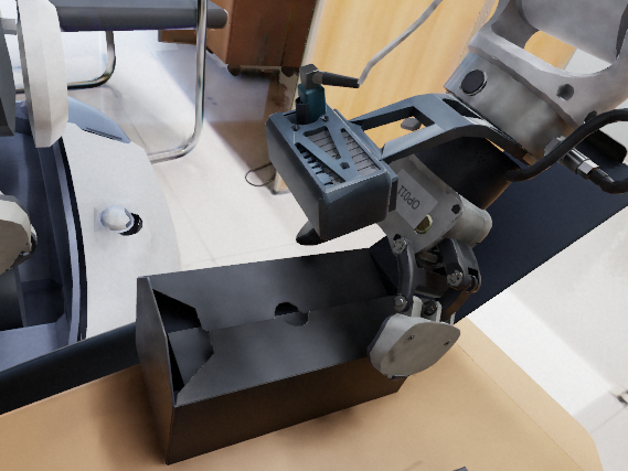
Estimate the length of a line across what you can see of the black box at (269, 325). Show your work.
Actual size ≈ 11.6 cm
Edges: (259, 261), (287, 427)
Size in pixels = √((287 − 259)² + (427 − 261)²) = 168 px
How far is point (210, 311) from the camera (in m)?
0.303
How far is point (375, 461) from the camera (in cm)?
32.5
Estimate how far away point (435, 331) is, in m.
0.269
